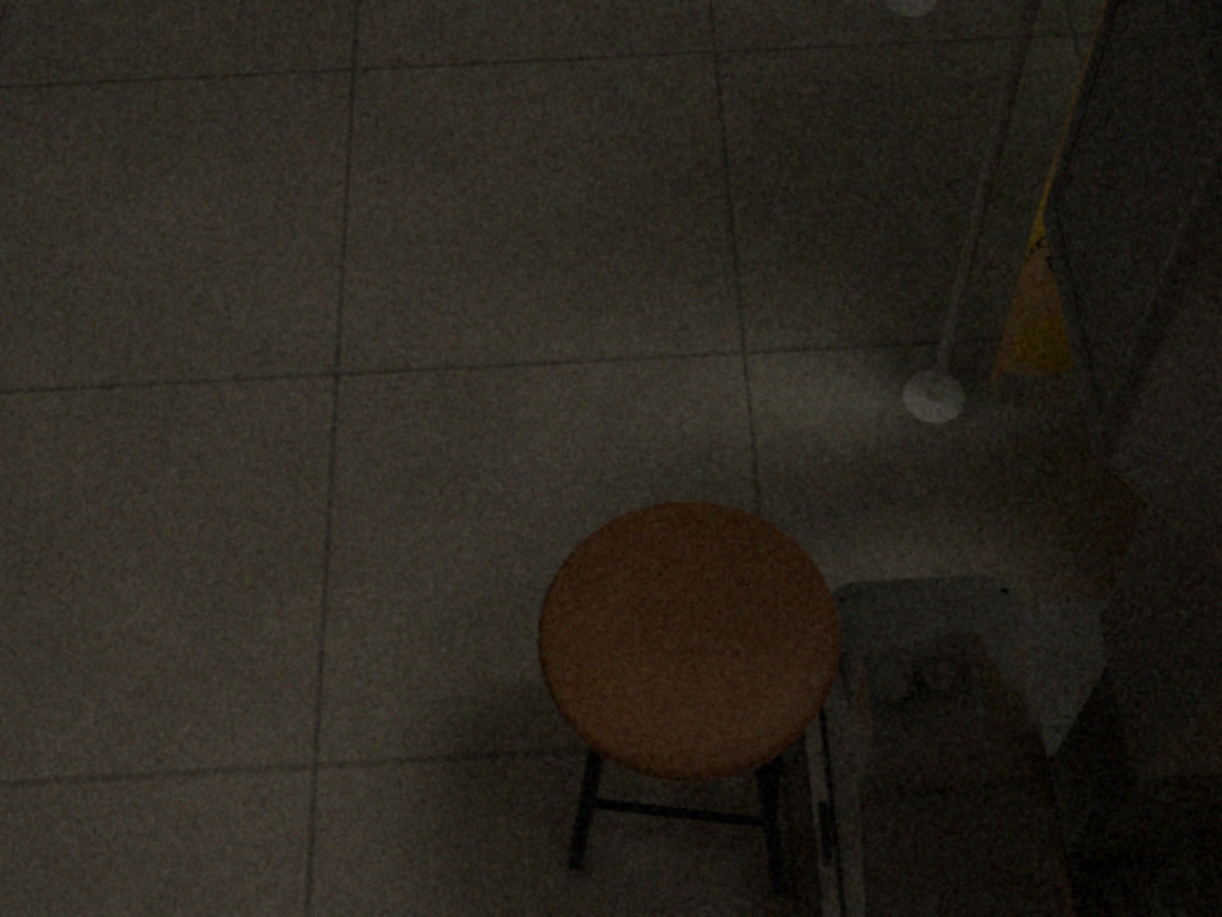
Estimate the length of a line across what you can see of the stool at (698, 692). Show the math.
Physical size ~ 28.6 cm
Endpoints: (542, 675), (822, 706)
Size in pixels = sqrt((822 - 542)**2 + (706 - 675)**2) = 282 px
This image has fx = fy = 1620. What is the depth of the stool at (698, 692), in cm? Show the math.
Distance = focal length * physical size / size in pixels = 1620 * 28.6 / 282 = 164.3 cm
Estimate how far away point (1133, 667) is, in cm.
142.6
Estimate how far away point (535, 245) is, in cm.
249.0
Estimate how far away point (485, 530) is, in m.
2.243
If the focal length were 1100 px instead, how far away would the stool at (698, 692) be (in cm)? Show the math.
Distance = focal length * physical size / size in pixels = 1100 * 28.6 / 282 = 111.6 cm
